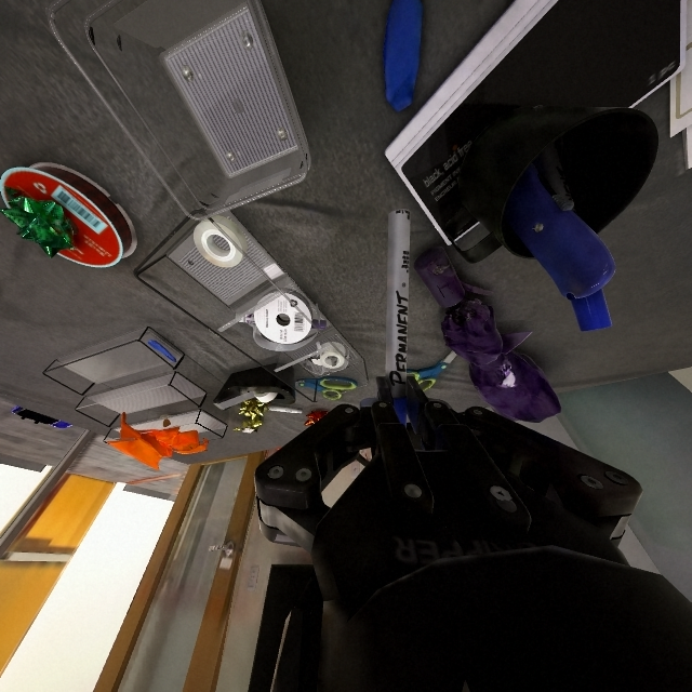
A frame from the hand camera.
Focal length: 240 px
please estimate depth for the clear divided tray seen at (146, 397)
Answer in centimeters. Return JSON.
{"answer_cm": 47.9}
please estimate depth for the point at (595, 407)
Answer in centimeters. Return JSON.
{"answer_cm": 143.9}
please estimate depth for the green gift bow seen at (30, 216)
Answer in centimeters. Return JSON.
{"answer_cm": 23.3}
please estimate depth for the red ribbon spool seen at (116, 231)
Answer in centimeters. Return JSON.
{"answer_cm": 26.0}
please estimate depth for the point at (466, 87)
Answer in centimeters. Return JSON.
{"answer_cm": 18.7}
please estimate depth for the point at (338, 125)
Answer in centimeters. Return JSON.
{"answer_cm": 21.6}
the marker seen at (402, 228) further than 32cm from cam
Return JSON.
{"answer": false}
